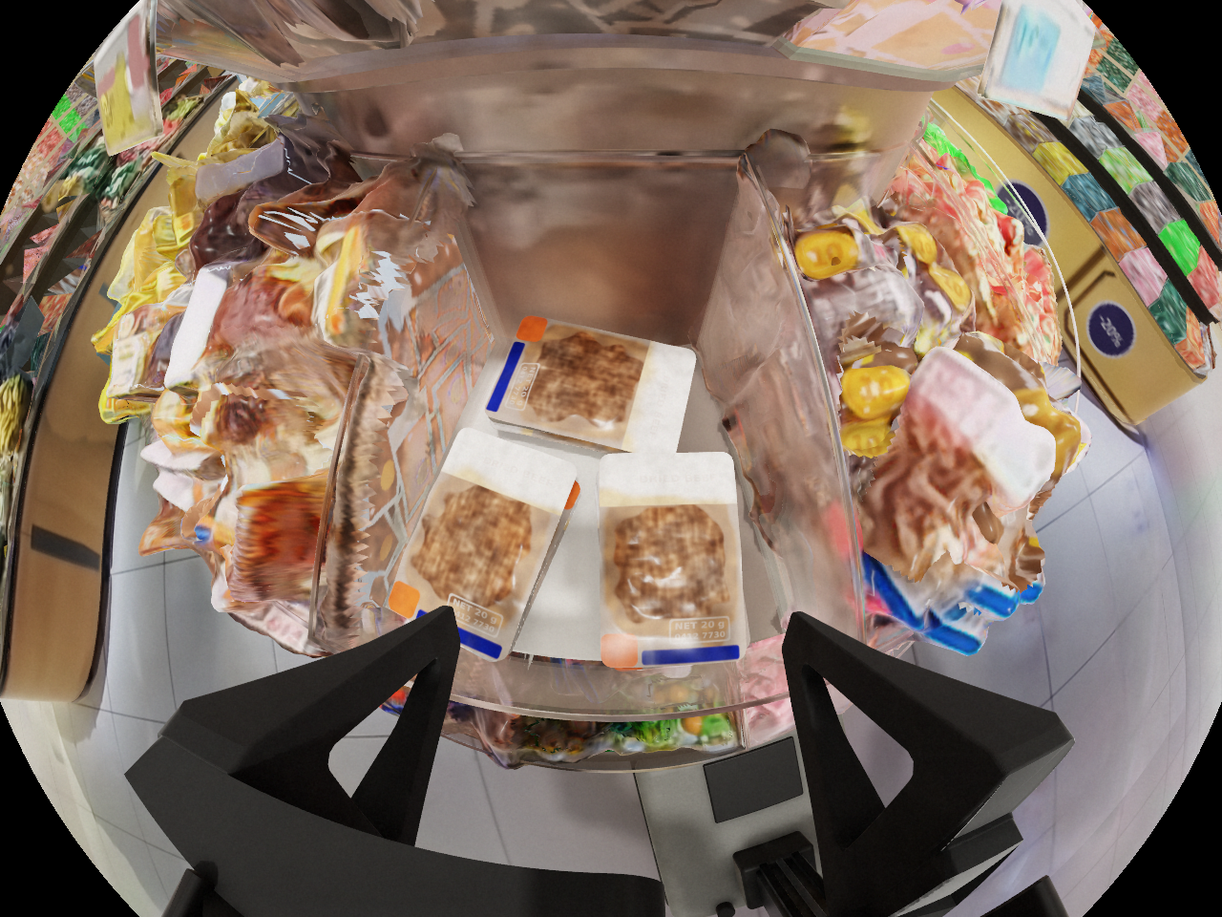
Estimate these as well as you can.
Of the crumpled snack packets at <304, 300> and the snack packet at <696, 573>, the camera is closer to the crumpled snack packets.
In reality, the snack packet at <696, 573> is 8.0 cm wide.
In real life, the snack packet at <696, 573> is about 11.7 cm long.
